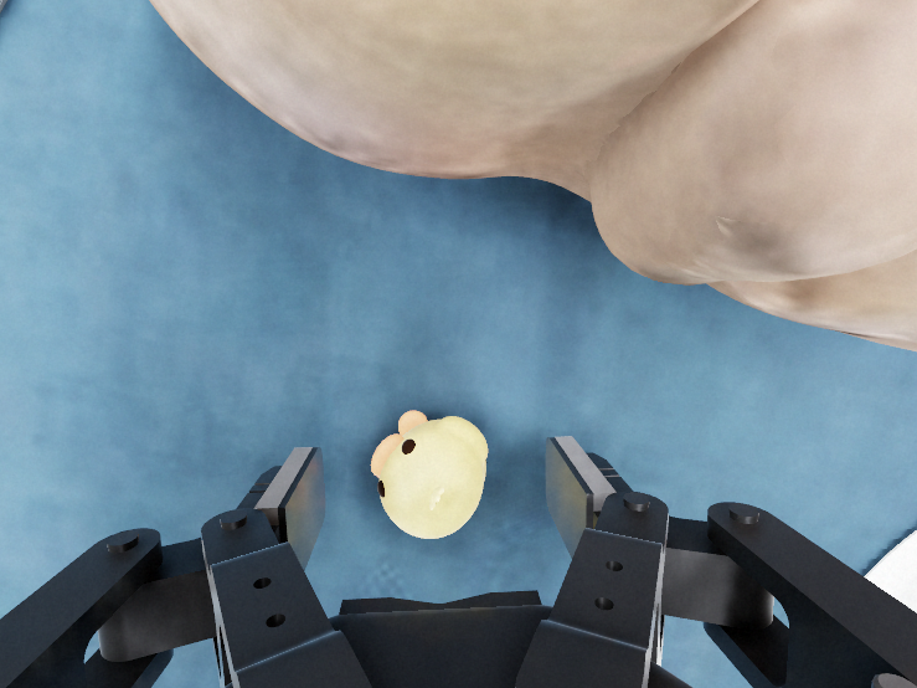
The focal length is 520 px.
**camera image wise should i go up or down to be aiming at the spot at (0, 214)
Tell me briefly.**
Head up to aim at the spot at (0, 214).

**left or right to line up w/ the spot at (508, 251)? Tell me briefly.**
Right for the spot at (508, 251).

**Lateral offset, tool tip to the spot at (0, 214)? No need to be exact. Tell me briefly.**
Best guess: 5 in left.

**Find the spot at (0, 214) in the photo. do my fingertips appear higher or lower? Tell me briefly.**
In the photo, the fingertips appear lower than the spot at (0, 214).

